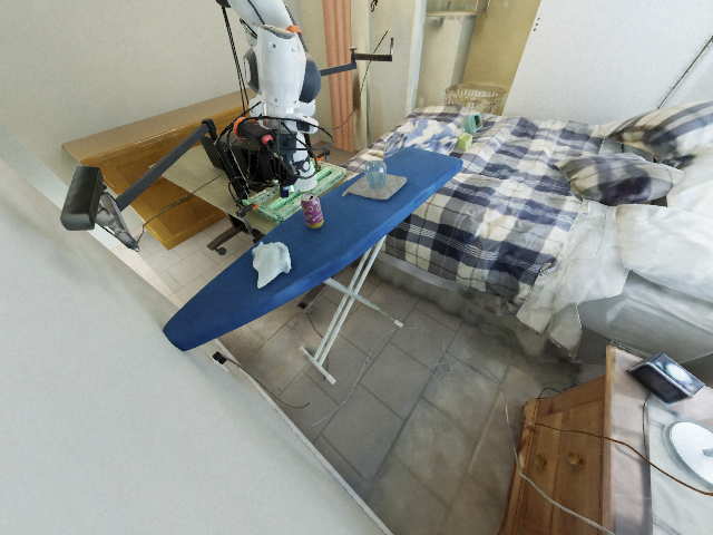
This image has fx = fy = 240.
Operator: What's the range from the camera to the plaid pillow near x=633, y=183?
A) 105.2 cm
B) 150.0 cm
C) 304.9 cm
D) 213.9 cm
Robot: A
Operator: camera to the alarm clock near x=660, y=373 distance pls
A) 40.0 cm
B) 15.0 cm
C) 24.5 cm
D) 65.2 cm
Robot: D
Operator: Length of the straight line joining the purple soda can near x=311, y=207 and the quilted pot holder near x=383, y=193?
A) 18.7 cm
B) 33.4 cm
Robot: B
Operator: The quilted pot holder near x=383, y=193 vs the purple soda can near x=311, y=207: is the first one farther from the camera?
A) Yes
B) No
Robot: A
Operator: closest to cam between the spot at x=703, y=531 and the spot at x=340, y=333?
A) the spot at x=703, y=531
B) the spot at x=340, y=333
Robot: A
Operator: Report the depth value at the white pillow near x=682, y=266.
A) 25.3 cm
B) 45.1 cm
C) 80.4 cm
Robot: C
